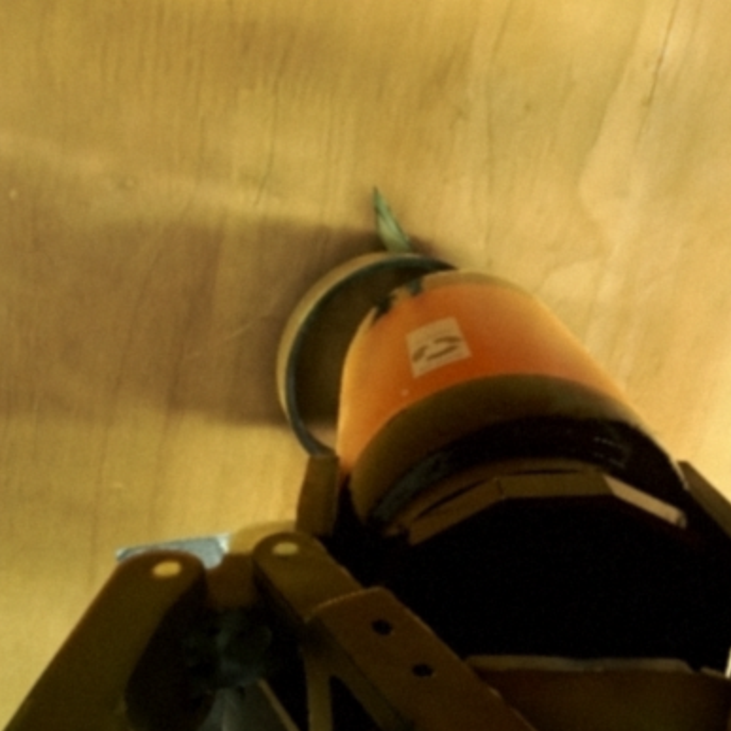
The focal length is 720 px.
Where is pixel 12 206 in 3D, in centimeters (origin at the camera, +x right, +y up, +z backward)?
(-10.8, 4.8, -22.3)

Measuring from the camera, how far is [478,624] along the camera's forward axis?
0.120 meters

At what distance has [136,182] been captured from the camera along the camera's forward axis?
233 millimetres

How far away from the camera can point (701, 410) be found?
328 millimetres

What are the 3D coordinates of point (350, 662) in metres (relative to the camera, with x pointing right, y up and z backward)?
(-0.002, -0.036, -0.084)

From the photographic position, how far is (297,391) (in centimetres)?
26.6

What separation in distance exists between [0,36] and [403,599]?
197 mm

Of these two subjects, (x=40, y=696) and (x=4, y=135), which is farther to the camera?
(x=4, y=135)

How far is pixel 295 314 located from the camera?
0.824ft

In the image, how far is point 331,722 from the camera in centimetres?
9.2

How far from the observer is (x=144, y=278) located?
0.788 feet

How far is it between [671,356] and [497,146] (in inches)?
4.82

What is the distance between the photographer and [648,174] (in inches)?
11.39

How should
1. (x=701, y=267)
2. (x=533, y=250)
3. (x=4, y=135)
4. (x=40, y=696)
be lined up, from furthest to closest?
1. (x=701, y=267)
2. (x=533, y=250)
3. (x=4, y=135)
4. (x=40, y=696)

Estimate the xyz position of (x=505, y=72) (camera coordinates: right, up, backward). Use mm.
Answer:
(49, 101, -262)

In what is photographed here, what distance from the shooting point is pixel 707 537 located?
0.132m

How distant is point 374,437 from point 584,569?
45 millimetres

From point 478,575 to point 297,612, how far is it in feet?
0.113

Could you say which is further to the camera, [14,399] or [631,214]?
[631,214]

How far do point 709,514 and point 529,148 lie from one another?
17.5cm

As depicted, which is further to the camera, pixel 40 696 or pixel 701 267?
pixel 701 267

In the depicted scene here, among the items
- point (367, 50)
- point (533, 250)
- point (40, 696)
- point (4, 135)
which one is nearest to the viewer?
point (40, 696)

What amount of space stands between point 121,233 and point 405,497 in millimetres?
156
